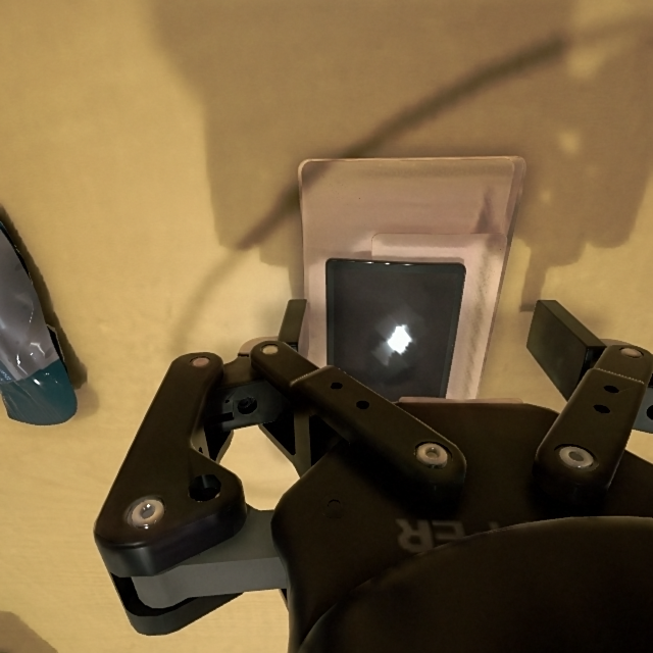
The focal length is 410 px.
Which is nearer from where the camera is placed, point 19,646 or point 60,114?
point 60,114

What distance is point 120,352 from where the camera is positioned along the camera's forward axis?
0.619ft

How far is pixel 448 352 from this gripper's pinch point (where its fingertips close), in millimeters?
23

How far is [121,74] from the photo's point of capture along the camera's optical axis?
13.7 cm

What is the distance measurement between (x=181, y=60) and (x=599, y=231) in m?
0.160

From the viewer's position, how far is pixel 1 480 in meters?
0.231

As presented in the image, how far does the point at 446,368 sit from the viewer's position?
16.8 cm

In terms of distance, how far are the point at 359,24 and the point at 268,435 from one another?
12.9 centimetres

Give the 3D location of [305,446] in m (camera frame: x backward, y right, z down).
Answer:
(-0.103, -0.005, 0.030)

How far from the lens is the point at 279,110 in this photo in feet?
0.461

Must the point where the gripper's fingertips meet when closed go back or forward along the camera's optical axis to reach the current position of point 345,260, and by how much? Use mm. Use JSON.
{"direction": "back", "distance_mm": 22}

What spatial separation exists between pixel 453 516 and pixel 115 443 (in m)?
0.197

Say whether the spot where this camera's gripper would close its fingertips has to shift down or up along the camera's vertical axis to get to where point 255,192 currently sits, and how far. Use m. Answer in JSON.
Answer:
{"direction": "up", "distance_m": 0.043}

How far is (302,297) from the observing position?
0.172 metres

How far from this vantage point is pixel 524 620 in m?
0.035

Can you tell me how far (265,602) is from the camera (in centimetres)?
27.7

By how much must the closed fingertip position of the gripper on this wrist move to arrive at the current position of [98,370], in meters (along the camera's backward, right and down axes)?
(-0.022, -0.143, 0.028)

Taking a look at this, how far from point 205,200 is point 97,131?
43 millimetres

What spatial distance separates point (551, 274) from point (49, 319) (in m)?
0.214

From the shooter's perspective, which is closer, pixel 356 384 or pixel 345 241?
pixel 356 384

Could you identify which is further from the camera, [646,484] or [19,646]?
[19,646]

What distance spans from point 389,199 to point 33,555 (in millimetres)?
307

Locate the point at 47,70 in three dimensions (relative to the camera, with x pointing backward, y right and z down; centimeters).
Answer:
(-13.8, -9.3, -8.6)

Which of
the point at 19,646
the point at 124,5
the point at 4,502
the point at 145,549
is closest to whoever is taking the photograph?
the point at 145,549

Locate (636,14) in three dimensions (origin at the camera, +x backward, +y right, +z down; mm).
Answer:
(-125, 94, -94)

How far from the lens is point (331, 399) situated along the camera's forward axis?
89 millimetres

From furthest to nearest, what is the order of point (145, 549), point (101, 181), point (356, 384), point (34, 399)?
point (34, 399) → point (101, 181) → point (356, 384) → point (145, 549)
